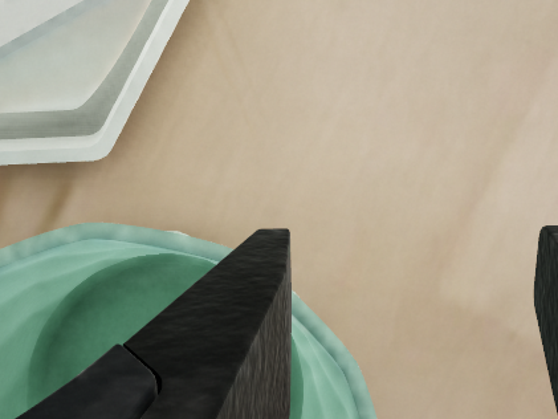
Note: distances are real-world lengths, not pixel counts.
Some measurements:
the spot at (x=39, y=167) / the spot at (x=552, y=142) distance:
13.1 cm
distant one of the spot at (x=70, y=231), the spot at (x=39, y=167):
the spot at (x=39, y=167)
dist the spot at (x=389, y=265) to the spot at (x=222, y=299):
16.7 cm
